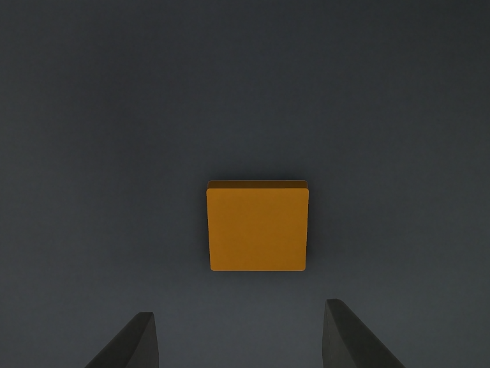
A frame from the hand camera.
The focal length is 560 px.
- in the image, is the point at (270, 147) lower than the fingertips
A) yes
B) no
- B
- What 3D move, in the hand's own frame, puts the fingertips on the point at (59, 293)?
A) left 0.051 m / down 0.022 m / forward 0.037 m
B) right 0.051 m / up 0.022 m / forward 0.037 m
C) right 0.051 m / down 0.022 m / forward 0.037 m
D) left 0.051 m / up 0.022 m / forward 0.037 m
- A
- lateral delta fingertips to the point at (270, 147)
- Right 0.007 m.
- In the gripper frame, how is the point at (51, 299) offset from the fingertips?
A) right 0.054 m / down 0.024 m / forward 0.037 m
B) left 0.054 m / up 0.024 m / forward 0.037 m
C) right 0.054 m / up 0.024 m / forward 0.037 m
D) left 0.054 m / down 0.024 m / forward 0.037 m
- D
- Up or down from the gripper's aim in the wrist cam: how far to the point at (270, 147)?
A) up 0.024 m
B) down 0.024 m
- A
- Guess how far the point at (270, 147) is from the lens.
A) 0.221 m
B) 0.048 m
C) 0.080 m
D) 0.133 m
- D
